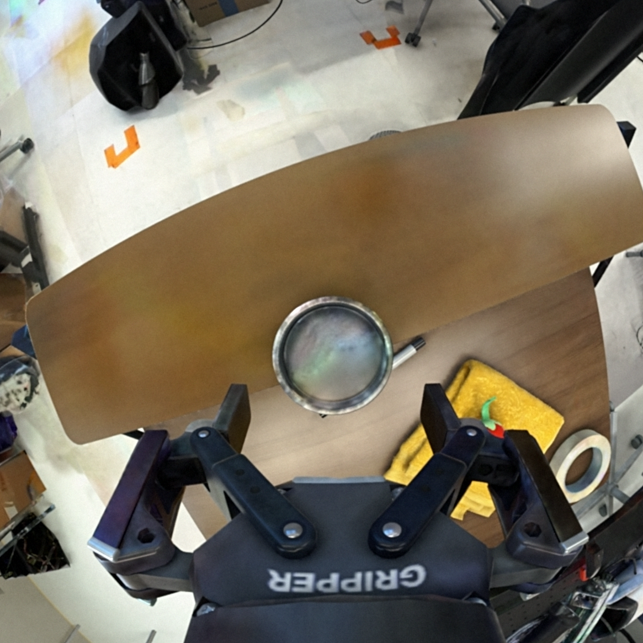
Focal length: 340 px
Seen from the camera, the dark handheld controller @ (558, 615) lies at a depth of 30.5 centimeters.
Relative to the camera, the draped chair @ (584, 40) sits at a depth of 42.1 centimeters.
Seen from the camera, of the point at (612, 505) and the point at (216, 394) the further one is the point at (612, 505).
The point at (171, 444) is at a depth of 11.8 centimeters.
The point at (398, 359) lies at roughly 36.1 centimeters from the camera.
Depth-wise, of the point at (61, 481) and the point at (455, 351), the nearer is the point at (455, 351).
